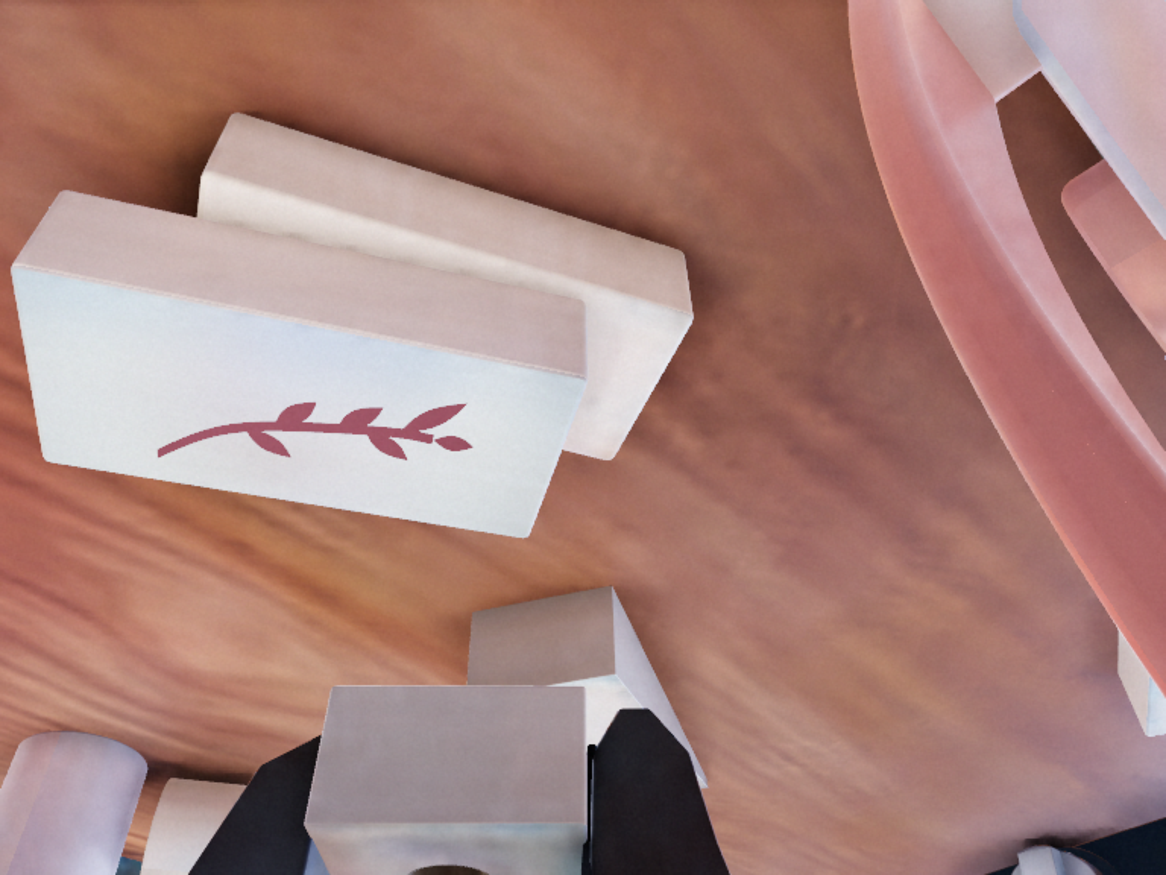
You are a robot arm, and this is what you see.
**Question:** Roughly how long would you say the white rectangular block at (352, 365) is? Measure in mm. Just the number.
**Answer:** 61

**Question:** How broad is the white rectangular block at (352, 365)? Measure in mm. Just the number.
**Answer:** 33

**Question:** Distance, the rectangular block at (507, 242) to the white rectangular block at (352, 365)? Measure in mm. Just the number.
**Answer:** 25

